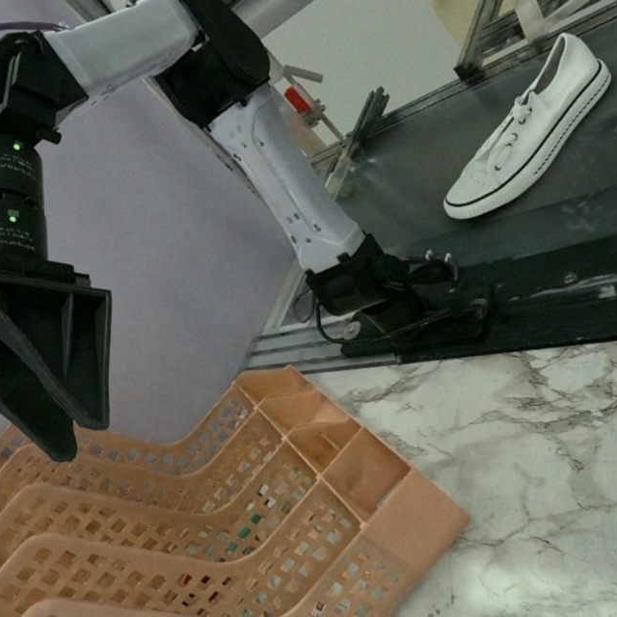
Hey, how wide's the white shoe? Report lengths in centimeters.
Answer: approximately 8.3 centimetres
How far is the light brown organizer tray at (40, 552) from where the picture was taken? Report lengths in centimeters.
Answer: approximately 67.5 centimetres
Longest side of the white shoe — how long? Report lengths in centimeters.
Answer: approximately 24.4 centimetres
